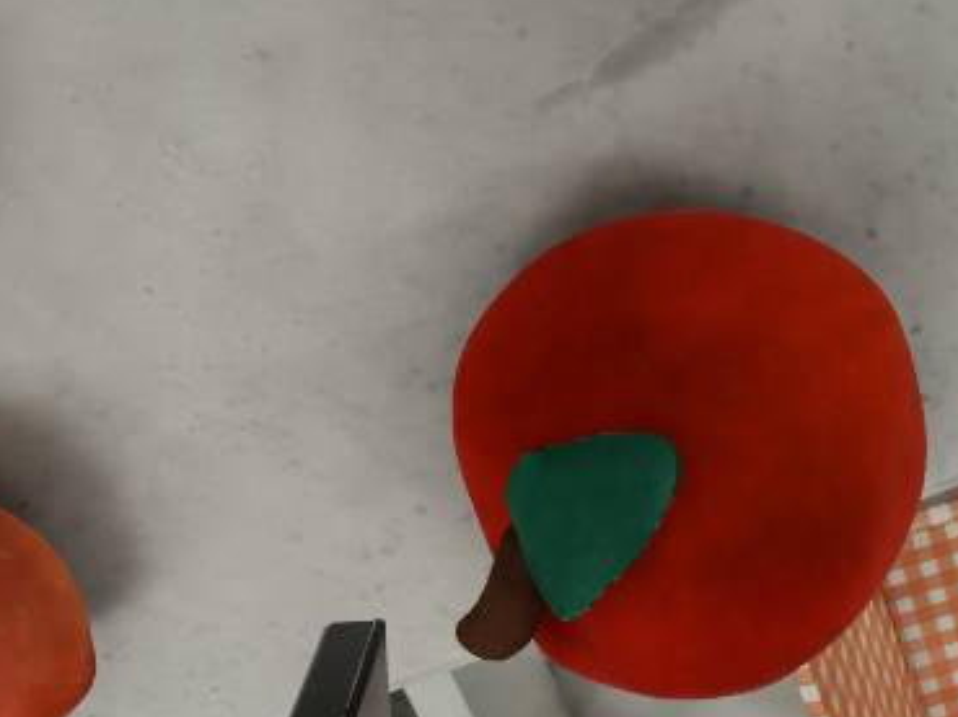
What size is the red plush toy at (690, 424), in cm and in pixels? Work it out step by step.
Physical size ~ 7.6 cm
Edge pixels: (690, 210), (690, 698)
Size in the image = 698 - 210 = 488 px
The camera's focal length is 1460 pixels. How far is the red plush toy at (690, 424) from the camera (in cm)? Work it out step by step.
Distance = focal length * physical size / size in the image = 1460 * 7.6 / 488 = 22.7 cm
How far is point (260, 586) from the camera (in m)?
0.292
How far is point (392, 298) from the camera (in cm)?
27.5
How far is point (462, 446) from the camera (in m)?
0.243
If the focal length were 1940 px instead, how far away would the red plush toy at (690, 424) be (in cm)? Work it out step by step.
Distance = focal length * physical size / size in the image = 1940 * 7.6 / 488 = 30.2 cm
